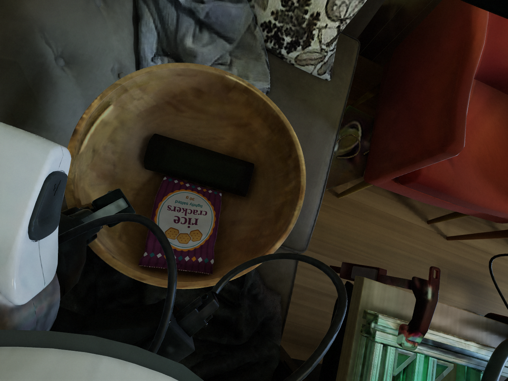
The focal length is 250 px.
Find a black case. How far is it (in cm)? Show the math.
Pixel: (174, 164)
Edge pixels: (146, 150), (250, 179)
Size in pixels = √((250 − 146)² + (179 − 150)²) = 108 px
True size ≈ 16.0 cm
Distance = focal length × true size ÷ size in pixels = 250 × 16.0 ÷ 108 = 37.0 cm
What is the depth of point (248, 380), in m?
0.572
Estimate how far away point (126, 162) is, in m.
0.355
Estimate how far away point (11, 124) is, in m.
0.425
